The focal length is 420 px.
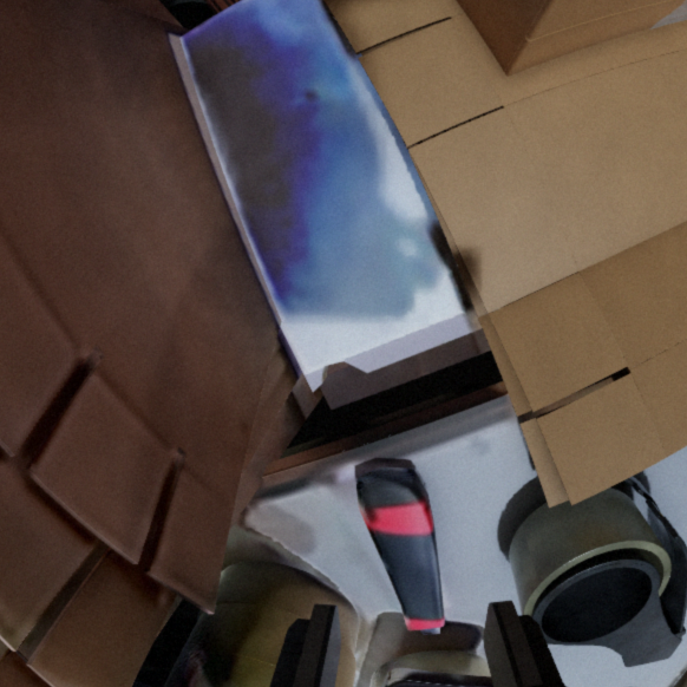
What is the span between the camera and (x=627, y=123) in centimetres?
17.3

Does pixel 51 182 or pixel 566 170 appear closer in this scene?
pixel 51 182

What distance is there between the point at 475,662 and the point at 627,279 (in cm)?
30.5

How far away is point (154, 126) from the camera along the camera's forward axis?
203mm

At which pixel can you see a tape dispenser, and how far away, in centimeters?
(564, 563), 16.8 centimeters

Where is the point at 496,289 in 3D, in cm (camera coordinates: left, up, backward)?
(-8.0, 2.9, -21.2)

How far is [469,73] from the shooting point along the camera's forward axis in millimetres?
184

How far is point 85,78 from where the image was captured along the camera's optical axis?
14.7 cm

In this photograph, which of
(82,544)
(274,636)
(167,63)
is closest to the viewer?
(82,544)

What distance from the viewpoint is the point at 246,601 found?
0.230 m

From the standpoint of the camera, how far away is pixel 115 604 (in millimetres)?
96

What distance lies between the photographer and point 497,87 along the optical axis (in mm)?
183

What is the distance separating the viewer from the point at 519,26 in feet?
0.431

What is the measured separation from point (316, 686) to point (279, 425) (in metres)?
0.232

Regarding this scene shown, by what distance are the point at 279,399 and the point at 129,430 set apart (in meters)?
0.143

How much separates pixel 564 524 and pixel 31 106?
0.311m

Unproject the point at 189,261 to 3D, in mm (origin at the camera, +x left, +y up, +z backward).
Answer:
(80, 42, -208)

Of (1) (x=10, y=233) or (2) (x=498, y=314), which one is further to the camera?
(2) (x=498, y=314)
